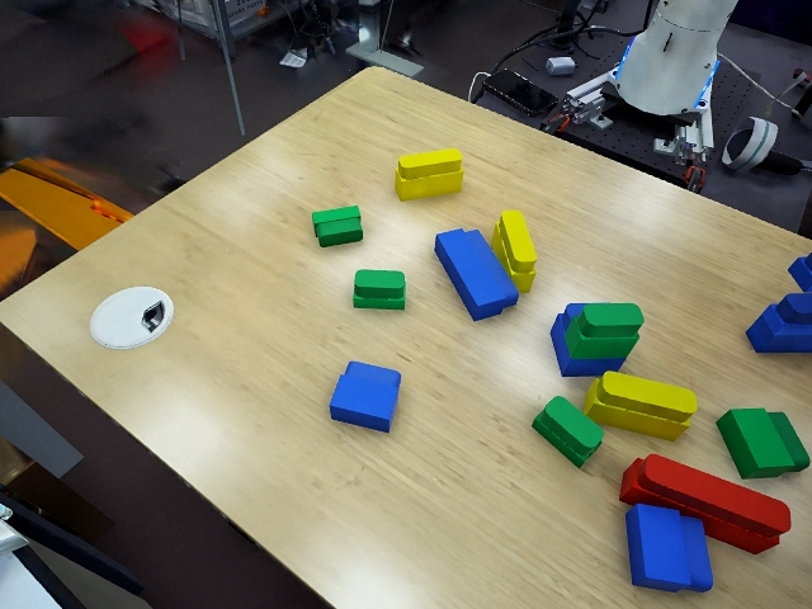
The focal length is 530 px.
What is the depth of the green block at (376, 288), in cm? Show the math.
Actual span ≈ 6.2 cm
Opposite edges: (354, 288), (405, 290)
Span in the image = √((405 − 354)² + (290 − 288)²) = 51 px
Distance = focal length × actual span / span in the image = 530 × 6.2 / 51 = 64.4 cm
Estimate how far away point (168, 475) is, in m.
1.279
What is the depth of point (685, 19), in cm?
83.2
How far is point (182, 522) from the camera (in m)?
1.214
